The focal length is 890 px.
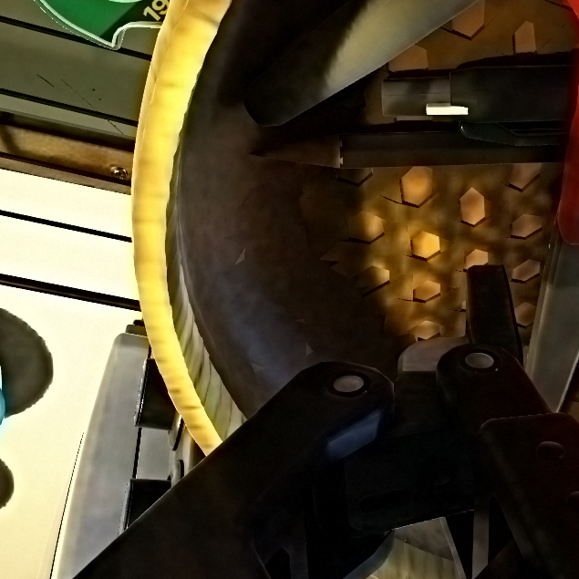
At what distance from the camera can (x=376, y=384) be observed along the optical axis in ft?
0.391

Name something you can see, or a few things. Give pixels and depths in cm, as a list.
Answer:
- gel pen (477, 92): 16.0 cm
- grey marker (345, 38): 14.8 cm

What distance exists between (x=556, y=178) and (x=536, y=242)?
0.72 inches

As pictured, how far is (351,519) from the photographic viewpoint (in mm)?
121

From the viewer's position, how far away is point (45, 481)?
0.695 m

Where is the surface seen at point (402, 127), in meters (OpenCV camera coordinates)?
(0.023, -0.033, 0.178)

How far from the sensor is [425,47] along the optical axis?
165mm

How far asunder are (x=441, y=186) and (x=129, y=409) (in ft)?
1.182

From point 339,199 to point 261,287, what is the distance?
0.028m

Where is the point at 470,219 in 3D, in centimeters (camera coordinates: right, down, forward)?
(4.1, -1.6, 19.5)

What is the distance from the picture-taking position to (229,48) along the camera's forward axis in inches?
6.01

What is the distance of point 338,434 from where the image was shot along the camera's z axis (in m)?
0.111

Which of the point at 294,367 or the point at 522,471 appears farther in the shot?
the point at 294,367

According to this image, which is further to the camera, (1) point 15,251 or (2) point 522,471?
(1) point 15,251

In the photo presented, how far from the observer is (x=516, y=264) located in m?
0.203

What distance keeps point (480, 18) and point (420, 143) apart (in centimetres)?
2.7

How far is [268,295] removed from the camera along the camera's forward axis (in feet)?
0.663
